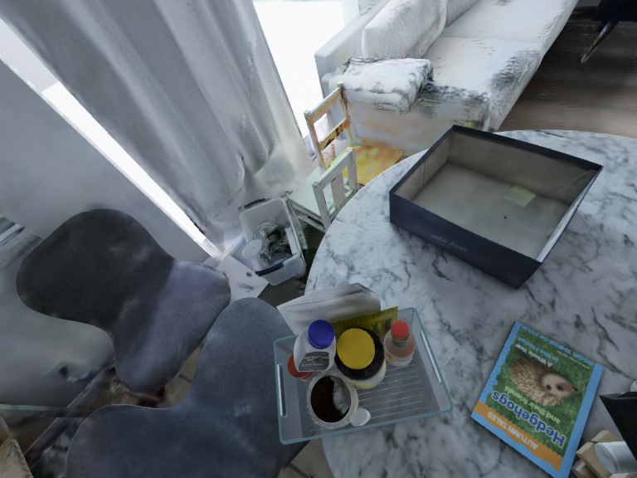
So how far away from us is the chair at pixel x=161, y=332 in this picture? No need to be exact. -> Approximately 101 cm
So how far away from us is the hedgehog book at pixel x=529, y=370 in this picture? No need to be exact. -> Approximately 47 cm
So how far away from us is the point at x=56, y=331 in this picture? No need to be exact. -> Approximately 114 cm
